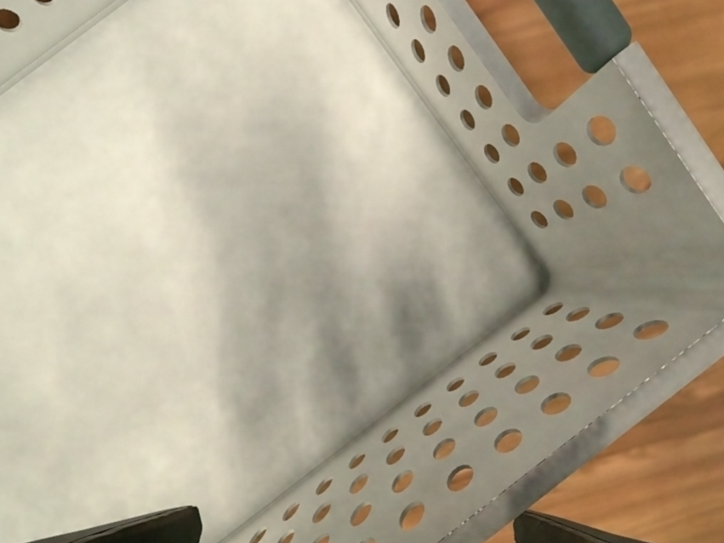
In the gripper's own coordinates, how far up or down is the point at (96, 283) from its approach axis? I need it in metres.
0.041 m up

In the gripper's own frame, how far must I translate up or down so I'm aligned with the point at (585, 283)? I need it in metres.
0.046 m up

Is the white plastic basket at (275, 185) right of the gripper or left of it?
Left

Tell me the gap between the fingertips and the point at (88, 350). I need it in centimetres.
12.2 cm

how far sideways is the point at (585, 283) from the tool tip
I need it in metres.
0.078 m right

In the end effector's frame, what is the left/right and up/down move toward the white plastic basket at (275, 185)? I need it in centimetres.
3.5 cm left, 7.5 cm up

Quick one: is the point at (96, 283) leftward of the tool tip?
Yes

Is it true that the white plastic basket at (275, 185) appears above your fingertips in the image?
Yes

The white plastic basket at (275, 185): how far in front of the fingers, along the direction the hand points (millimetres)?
81 mm

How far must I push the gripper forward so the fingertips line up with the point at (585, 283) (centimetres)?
5.0 cm

